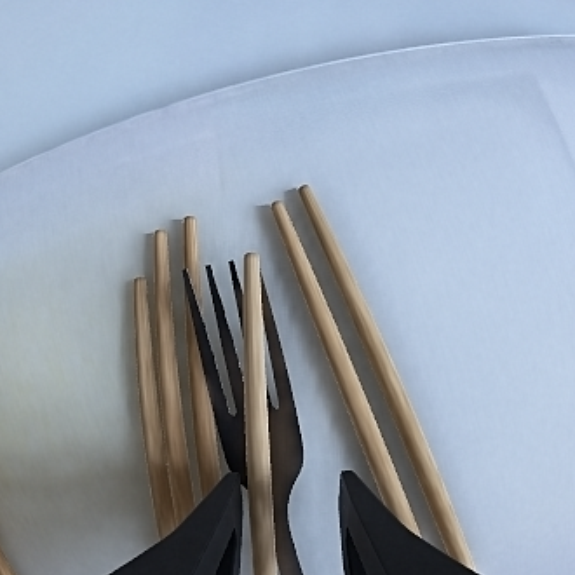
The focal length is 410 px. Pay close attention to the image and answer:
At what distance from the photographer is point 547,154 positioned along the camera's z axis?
0.116 meters

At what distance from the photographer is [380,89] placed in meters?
0.117

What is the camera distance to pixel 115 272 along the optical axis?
0.113 meters

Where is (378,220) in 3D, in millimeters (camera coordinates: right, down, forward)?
(27, -19, 115)

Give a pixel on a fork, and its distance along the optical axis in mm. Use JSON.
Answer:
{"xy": [288, 446], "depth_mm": 110}

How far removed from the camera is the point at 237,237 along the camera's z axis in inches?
4.49

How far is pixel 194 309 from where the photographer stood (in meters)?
0.101

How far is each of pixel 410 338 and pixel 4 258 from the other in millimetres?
132

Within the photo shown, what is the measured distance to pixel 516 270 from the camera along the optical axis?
114 millimetres

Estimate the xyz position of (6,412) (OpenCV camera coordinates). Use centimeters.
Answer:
(-9.5, 4.4, 11.1)

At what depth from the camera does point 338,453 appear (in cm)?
11.2

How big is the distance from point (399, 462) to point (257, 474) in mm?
45

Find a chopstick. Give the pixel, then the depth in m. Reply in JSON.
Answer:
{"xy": [263, 551], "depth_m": 0.094}

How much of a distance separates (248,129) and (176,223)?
1.40 inches

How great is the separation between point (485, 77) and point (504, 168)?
0.034 meters

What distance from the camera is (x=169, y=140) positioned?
4.54 inches
